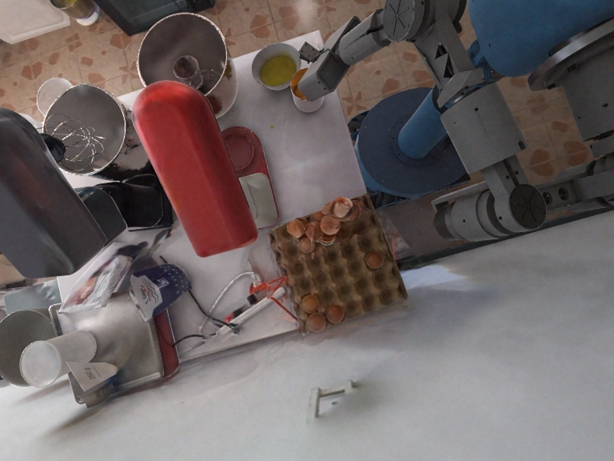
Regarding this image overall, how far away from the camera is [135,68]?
64.78 inches

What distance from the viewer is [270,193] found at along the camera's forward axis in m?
0.713

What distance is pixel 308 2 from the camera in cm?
157.7

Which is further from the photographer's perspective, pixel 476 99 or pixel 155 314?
pixel 155 314

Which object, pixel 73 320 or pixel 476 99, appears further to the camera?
pixel 73 320

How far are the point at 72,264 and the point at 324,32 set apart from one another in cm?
177.4

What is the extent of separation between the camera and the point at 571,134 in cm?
141.8

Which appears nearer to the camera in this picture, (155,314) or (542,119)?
(155,314)

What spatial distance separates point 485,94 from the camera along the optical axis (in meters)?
0.312

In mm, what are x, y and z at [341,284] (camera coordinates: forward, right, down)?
(664, 92, 142)

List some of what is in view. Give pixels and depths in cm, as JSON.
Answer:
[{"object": "packet", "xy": [83, 290], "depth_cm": 61.4}, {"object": "broken brown eggshell", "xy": [339, 210], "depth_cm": 59.4}, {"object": "translucent plastic cup", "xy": [79, 348], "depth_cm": 60.8}, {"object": "red stand mixer", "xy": [206, 163], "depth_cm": 39.5}]

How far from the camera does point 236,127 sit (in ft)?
2.412

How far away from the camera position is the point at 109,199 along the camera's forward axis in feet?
1.851

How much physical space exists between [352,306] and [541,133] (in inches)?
63.68

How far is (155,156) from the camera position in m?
0.385

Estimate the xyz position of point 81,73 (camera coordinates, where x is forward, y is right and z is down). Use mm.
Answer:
(1674, -1500, -1043)

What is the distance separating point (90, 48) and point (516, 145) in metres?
2.444

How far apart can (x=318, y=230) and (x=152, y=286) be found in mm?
466
